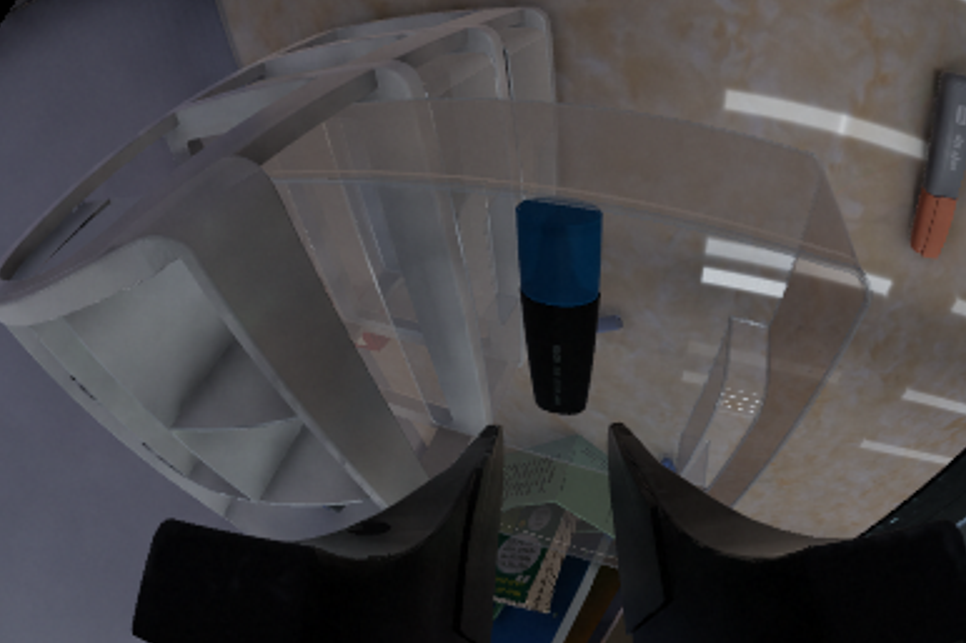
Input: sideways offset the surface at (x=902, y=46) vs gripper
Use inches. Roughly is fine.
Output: 7 in right, roughly.
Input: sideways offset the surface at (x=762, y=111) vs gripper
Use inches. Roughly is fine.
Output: 4 in right, roughly.
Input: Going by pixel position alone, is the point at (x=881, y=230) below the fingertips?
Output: No.
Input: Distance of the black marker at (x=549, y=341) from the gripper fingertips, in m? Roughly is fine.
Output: I estimate 0.03 m.
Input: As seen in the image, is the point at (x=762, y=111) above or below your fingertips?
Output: The point at (x=762, y=111) appears above the fingertips in the image.
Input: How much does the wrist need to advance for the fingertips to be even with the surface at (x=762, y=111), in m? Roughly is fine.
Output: It's 0.16 m.
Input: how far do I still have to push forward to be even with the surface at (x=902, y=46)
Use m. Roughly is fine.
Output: Approx. 0.14 m.
